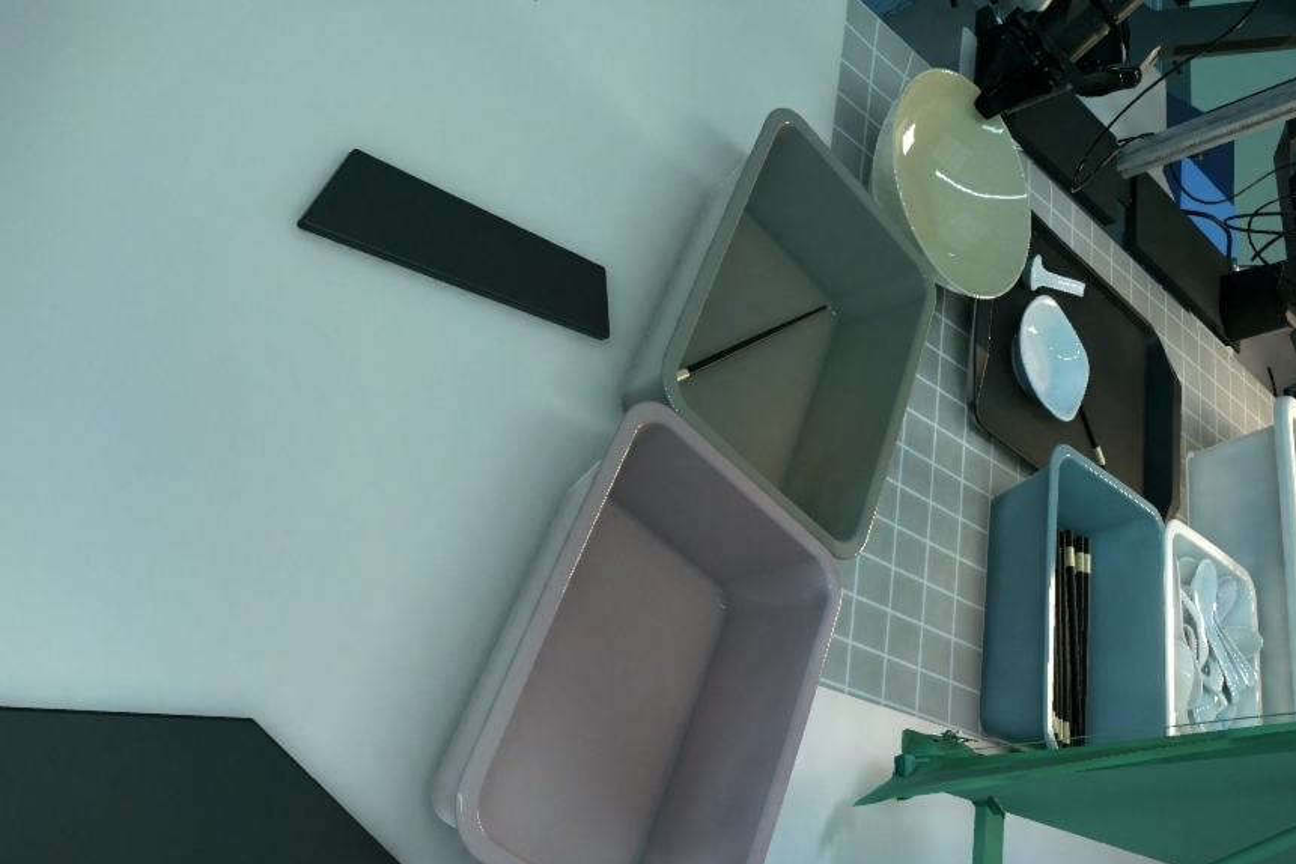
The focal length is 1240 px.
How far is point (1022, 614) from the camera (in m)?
1.148
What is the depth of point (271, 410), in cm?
71.2
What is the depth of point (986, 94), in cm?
120.1
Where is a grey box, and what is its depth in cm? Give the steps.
Position in the image: (834, 462)
Edges: (675, 272), (914, 379)
Span in the image = √((914 − 675)² + (379 − 272)²) = 262 px
Actual span ≈ 22.0 cm
Depth = focal length × actual span / span in the image = 1240 × 22.0 / 262 = 104.1 cm
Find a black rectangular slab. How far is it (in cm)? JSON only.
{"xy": [452, 247], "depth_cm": 81.3}
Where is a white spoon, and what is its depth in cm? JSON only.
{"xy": [1206, 583], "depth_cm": 138.5}
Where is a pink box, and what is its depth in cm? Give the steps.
Position in the image: (648, 652)
Edges: (513, 607), (801, 740)
Span in the image = √((801 − 513)² + (740 − 607)²) = 317 px
Actual span ≈ 21.5 cm
Depth = focal length × actual span / span in the image = 1240 × 21.5 / 317 = 84.1 cm
